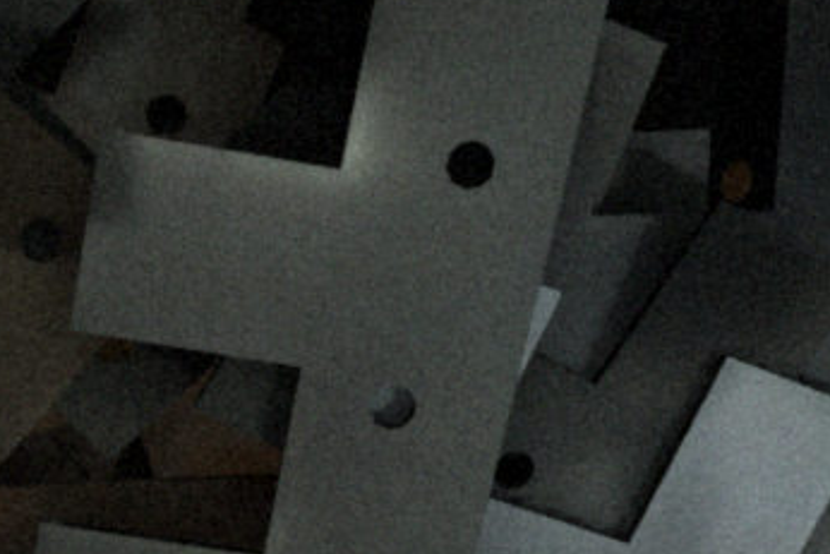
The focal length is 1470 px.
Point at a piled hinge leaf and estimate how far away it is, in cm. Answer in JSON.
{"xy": [572, 476], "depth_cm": 17.2}
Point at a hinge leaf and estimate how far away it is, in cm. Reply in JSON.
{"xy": [193, 260], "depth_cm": 15.4}
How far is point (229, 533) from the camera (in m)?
0.179
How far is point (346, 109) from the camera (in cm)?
16.8
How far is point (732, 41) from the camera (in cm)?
17.3
